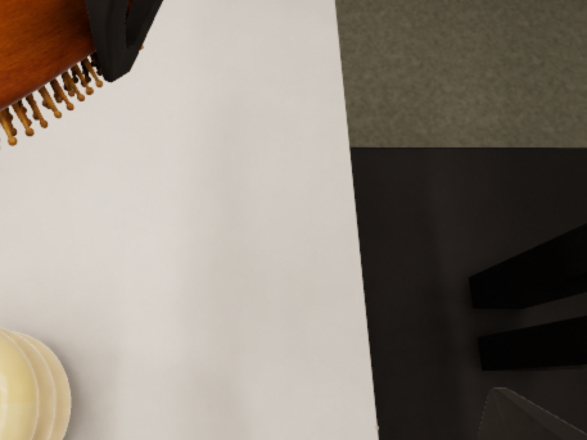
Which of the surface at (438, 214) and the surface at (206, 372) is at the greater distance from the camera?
the surface at (438, 214)
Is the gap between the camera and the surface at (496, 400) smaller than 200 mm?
yes
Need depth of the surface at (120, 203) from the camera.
416 mm
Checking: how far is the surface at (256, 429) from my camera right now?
381 mm
